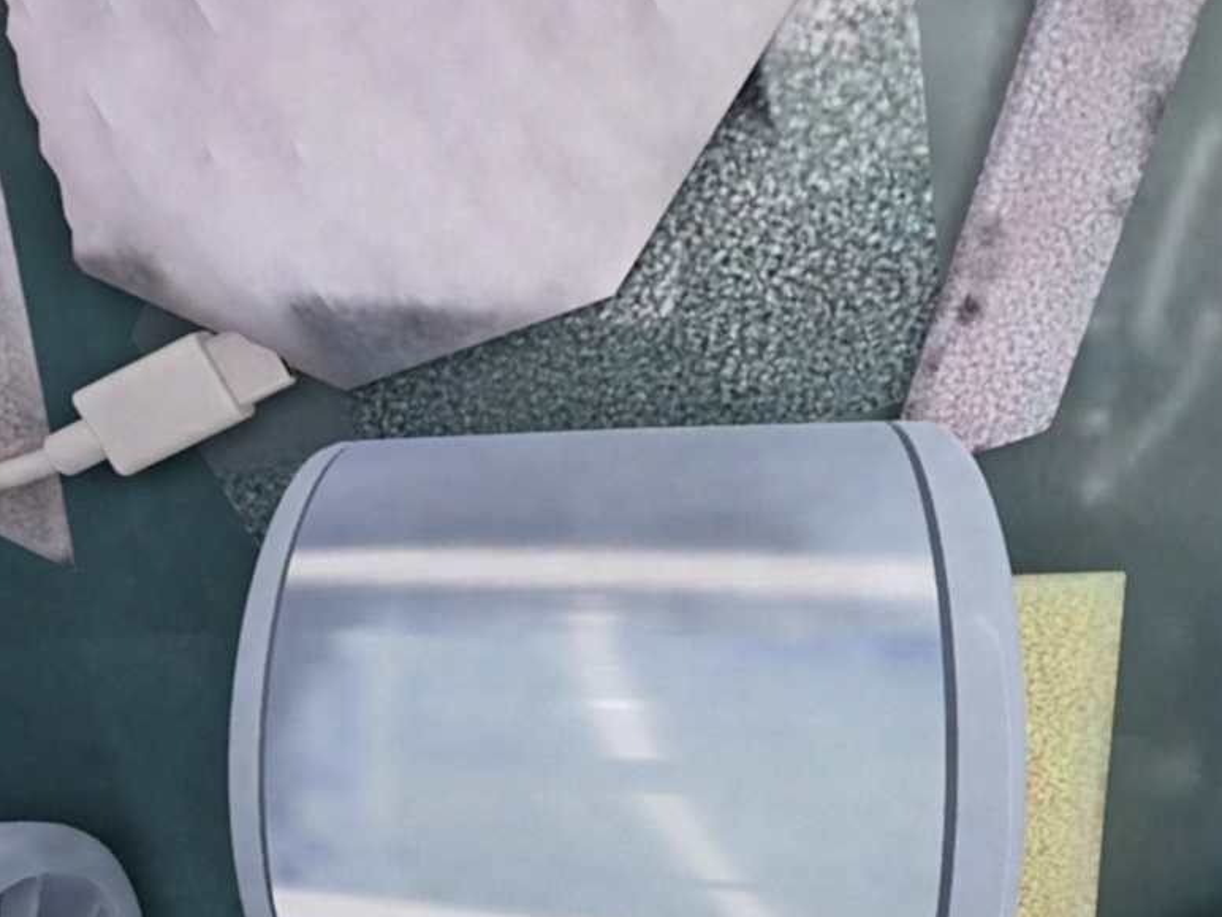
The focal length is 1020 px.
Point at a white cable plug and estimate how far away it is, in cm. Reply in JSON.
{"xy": [135, 418], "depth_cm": 11.5}
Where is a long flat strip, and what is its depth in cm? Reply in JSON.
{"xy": [1123, 67], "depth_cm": 10.7}
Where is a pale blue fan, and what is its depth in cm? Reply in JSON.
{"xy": [475, 700], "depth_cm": 7.5}
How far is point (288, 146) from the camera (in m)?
0.097
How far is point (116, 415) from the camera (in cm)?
11.5
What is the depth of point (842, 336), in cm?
11.8
